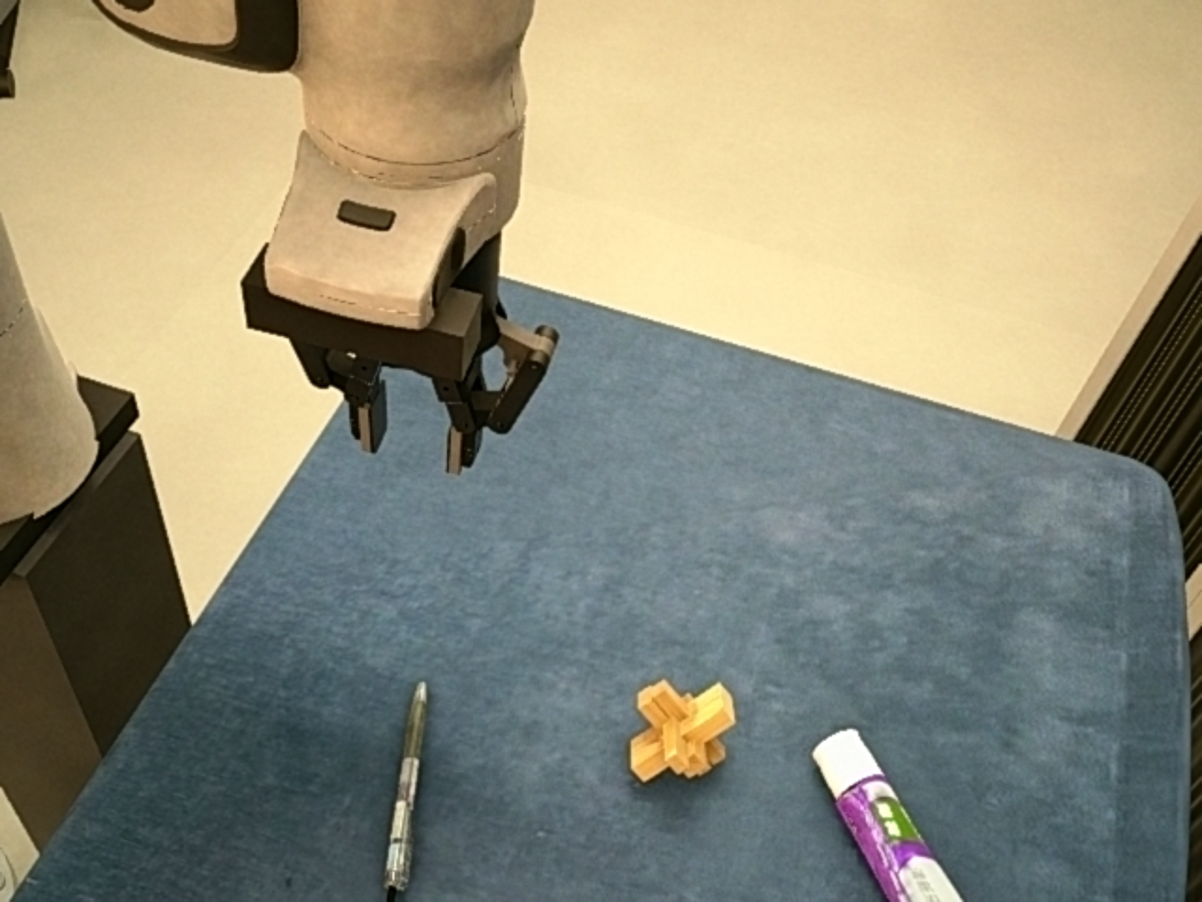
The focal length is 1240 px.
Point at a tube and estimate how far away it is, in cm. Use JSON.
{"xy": [889, 848], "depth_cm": 72.6}
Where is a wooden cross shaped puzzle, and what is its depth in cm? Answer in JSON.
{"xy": [682, 735], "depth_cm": 74.2}
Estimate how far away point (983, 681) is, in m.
0.842
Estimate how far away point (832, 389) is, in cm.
101.7
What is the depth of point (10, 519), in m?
0.826
